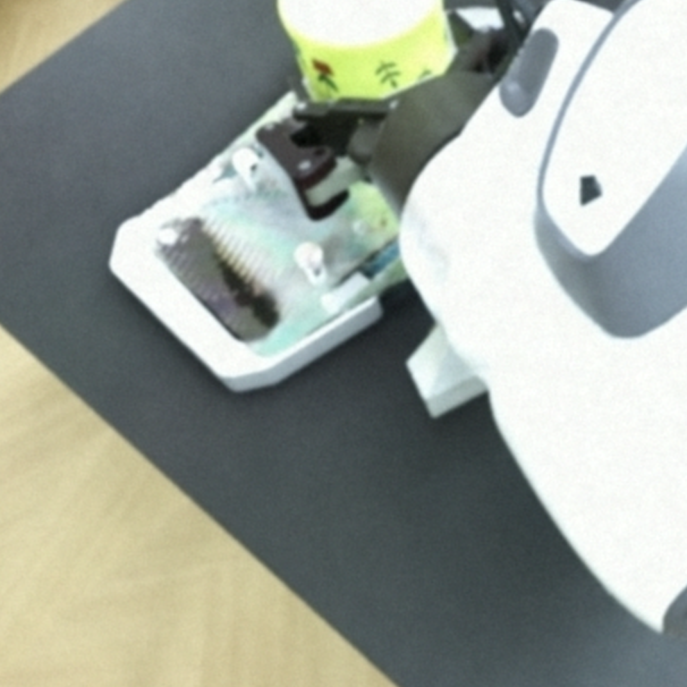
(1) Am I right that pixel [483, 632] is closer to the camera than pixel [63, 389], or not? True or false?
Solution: true
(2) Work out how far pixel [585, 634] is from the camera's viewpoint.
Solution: 368 millimeters
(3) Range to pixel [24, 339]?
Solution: 503 millimeters
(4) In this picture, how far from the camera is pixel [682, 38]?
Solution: 182 millimeters
